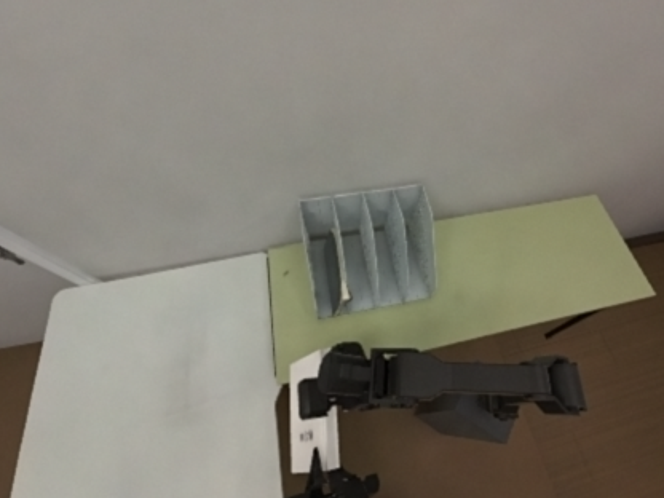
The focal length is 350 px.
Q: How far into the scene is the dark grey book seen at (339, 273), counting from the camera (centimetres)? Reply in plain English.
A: I'd estimate 92.1cm.
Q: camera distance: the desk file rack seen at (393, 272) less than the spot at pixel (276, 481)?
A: No
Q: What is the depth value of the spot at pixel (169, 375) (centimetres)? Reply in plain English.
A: 101.1cm or so.
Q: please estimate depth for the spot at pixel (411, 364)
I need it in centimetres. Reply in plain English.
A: Somewhere near 50.5cm.
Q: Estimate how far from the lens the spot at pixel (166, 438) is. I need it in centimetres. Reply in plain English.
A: 95.0cm, roughly.
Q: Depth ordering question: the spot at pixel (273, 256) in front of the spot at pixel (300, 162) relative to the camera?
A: No
